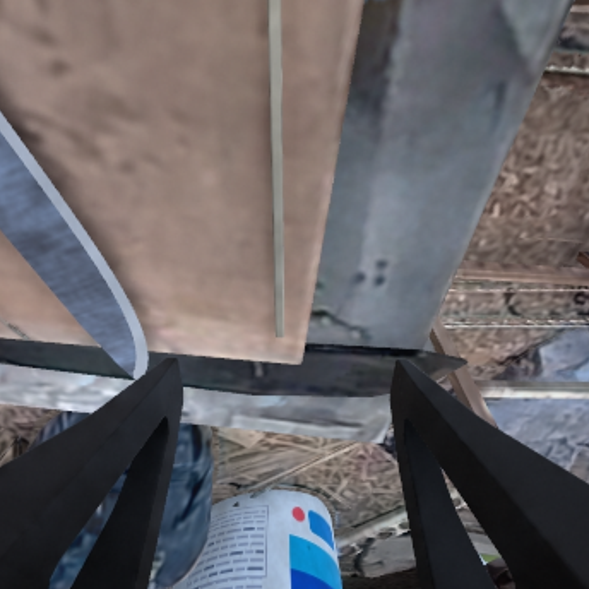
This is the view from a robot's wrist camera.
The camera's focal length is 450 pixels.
Prompt: Estimate how much forward motion is left before the fingertips draw level with the steel knife at [33, 202]. Report lengths in m.
Response: 0.050

Prompt: Going 0.09 m along the direction the fingers point: short of the thin light stick at [273, 69] still? True or false?
Response: False

Prompt: Estimate how much forward motion is left before the fingertips draw level with the point at [295, 91]. Report lengths in m.
Response: 0.057

Prompt: Is the TCP nearer the point at [312, 40] or the point at [543, 129]?
Response: point at [312, 40]

Prompt: Sideways, where's the thin light stick at [273, 69] compared to the fingertips in m?
Response: left by 0.004

Prompt: Tell me whether the steel knife at [33, 202] is left or right of the end effector.
Response: left

